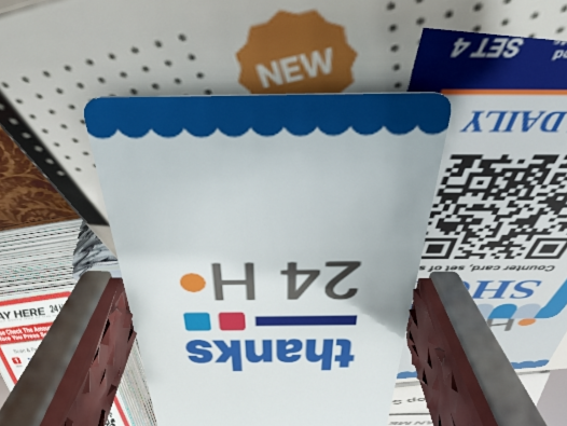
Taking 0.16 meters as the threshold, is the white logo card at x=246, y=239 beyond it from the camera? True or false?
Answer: False
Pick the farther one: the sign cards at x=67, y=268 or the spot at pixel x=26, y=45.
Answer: The sign cards at x=67, y=268
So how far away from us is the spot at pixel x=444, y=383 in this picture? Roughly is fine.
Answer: Around 0.07 meters
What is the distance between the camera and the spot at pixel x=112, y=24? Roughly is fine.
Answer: Around 0.06 meters
